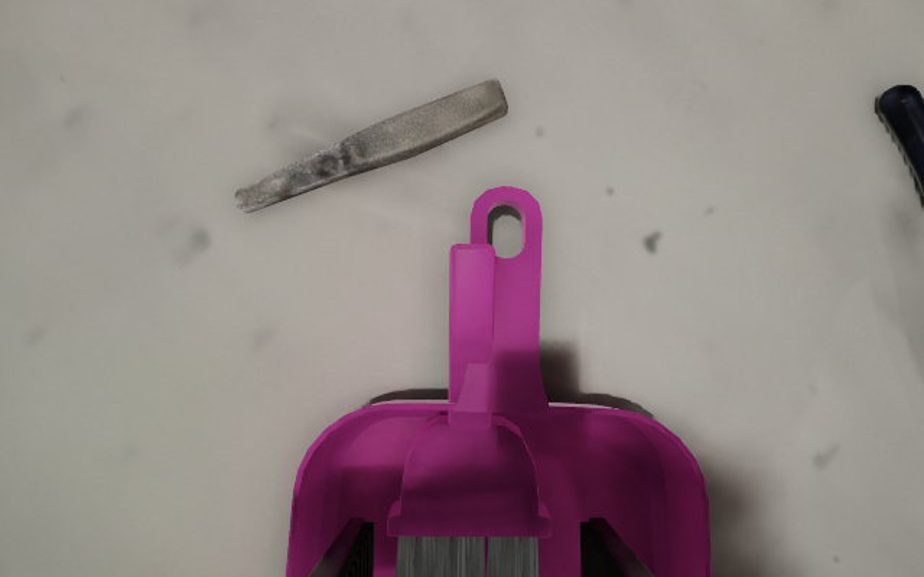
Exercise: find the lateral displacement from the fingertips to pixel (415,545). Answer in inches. left 0.8 inches
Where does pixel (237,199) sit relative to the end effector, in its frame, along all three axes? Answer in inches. left 3.4 inches, up 4.4 inches and forward 0.6 inches
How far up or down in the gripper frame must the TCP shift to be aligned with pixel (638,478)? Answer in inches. up 0.5 inches
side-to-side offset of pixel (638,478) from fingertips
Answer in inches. right 2.3 inches
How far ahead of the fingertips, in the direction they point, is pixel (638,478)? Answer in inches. 0.7 inches
